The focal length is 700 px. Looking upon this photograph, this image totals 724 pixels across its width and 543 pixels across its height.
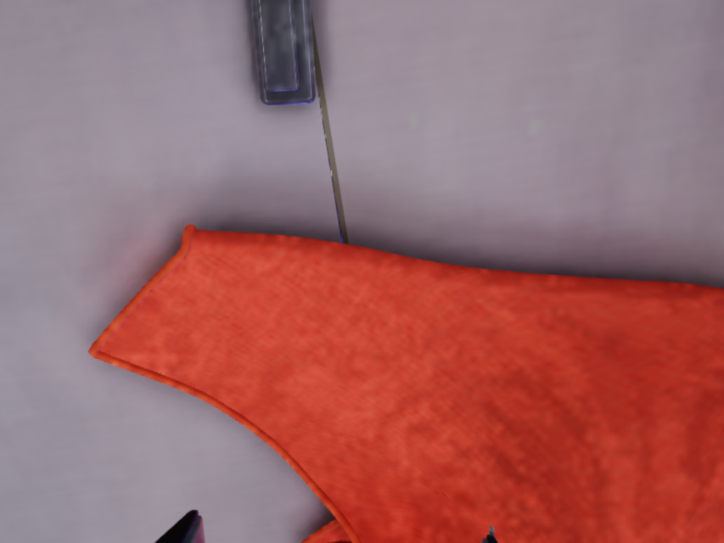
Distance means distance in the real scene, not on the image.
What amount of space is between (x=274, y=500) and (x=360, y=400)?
0.055 m

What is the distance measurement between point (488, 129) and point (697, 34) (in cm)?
5.8

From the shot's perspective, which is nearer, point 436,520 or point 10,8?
point 10,8

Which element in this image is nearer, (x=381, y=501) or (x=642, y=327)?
(x=642, y=327)

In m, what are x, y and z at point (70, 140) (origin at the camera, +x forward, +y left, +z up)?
(0.182, 0.075, 0.034)

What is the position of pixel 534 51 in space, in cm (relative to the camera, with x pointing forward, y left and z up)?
(18.1, -4.4, 5.7)

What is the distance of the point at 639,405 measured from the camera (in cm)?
18.4

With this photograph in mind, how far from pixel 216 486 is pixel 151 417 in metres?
0.032

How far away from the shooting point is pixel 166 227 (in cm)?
19.2

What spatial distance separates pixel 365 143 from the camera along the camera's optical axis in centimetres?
18.7

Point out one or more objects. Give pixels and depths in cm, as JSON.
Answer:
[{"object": "small dark grey bar", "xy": [275, 27], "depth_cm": 16.6}]

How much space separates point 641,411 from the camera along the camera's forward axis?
0.601ft

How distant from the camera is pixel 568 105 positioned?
18.7cm

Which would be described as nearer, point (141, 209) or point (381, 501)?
point (141, 209)

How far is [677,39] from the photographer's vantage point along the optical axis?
18.2 centimetres

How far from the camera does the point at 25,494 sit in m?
0.221

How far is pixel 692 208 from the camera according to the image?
0.200 m

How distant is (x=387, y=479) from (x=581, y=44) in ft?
0.438
